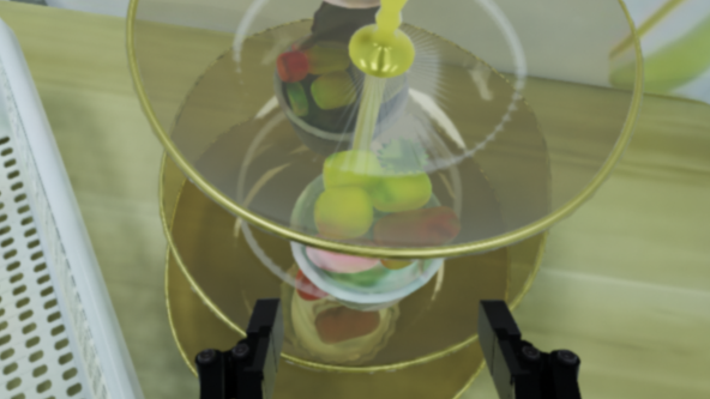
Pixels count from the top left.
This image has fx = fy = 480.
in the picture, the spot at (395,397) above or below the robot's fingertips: Below
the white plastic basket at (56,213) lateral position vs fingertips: Left: 6.6in
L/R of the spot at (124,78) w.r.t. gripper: Left
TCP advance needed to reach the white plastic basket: 3.2in
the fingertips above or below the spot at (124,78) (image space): Below
